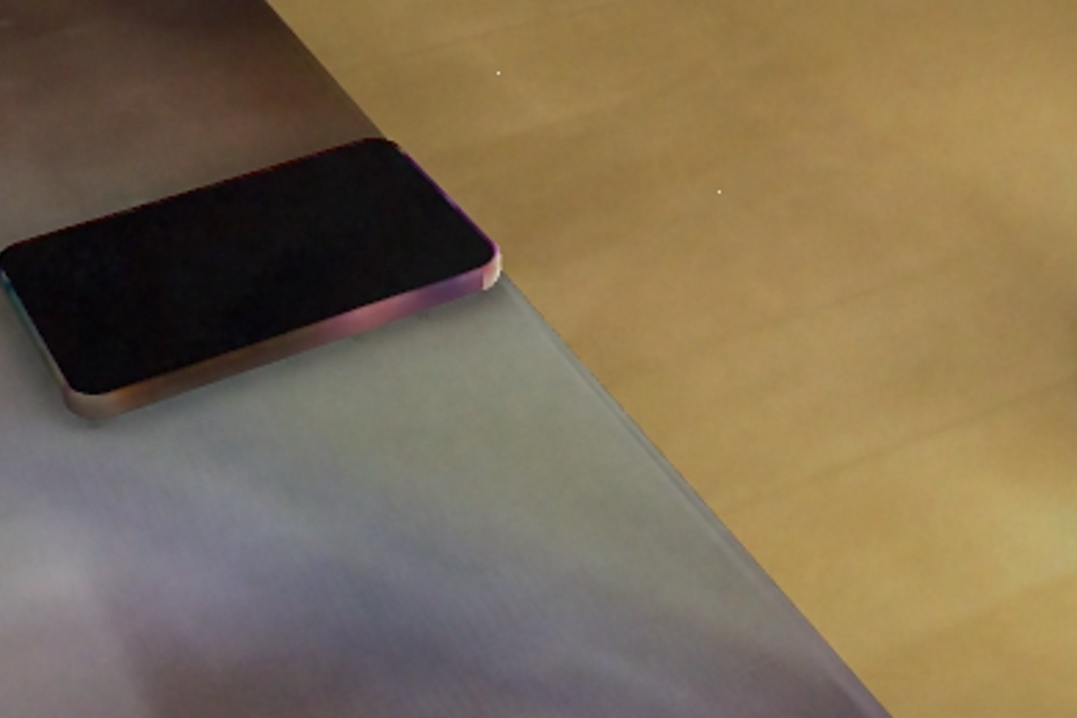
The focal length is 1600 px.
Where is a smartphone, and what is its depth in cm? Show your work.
Position in the image: (175, 288)
Edges: (27, 342), (452, 200)
Span in the image = sqrt((452 - 27)**2 + (342 - 200)**2) = 448 px
Physical span ~ 15.8 cm
Depth = focal length * physical span / span in the image = 1600 * 15.8 / 448 = 56.4 cm
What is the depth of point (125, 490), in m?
0.478
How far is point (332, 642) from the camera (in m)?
0.434
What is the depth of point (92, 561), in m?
0.457
